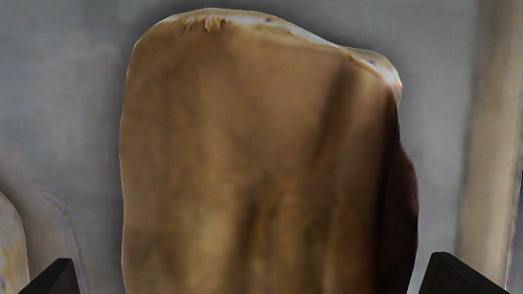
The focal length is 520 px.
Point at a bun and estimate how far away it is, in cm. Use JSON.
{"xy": [230, 220], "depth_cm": 10.9}
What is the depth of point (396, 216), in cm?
10.0
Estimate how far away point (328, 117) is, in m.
0.108
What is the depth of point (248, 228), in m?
0.111
